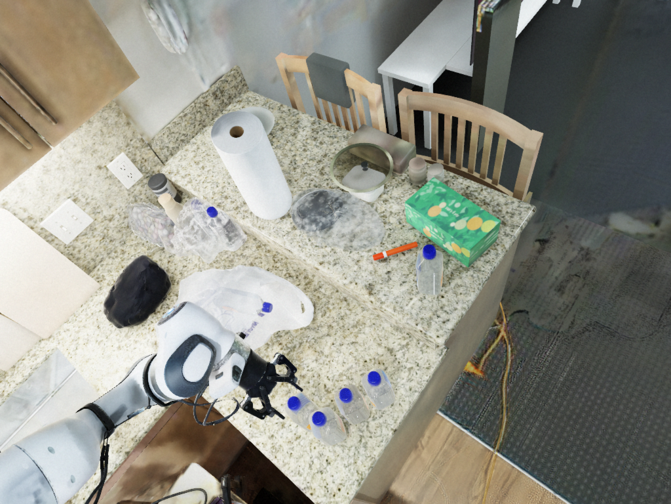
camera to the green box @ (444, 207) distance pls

3.8 feet

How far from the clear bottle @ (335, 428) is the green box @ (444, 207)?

2.0 feet

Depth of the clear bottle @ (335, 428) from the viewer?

3.2 feet

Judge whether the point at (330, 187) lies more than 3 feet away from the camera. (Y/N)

Y

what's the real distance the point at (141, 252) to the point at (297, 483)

3.1 feet

